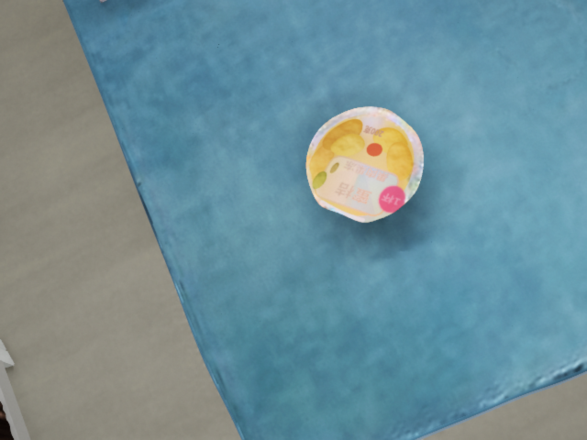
I need the width of the orange jelly cup seen at 355,182. [centimetres] Answer in JSON. -> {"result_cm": 9.1}
Say the depth of the orange jelly cup seen at 355,182. [centimetres] Answer in JSON. -> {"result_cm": 78.5}
